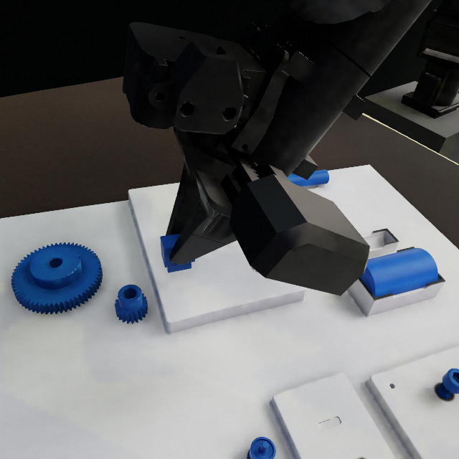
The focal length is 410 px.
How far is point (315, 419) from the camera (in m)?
0.236
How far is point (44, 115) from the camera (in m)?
0.499
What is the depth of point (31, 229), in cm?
34.2
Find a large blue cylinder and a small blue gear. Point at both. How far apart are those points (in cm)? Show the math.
Large blue cylinder: pixel (386, 279), depth ≈ 29.5 cm
Small blue gear: pixel (132, 303), depth ≈ 27.3 cm
Offset in the image plane ≈ 17.9 cm
Depth offset = 29.5 - 27.3 = 2.2 cm
Straight-line distance = √(offset in the image plane² + depth offset²) = √(17.9² + 2.2²) = 18.0 cm
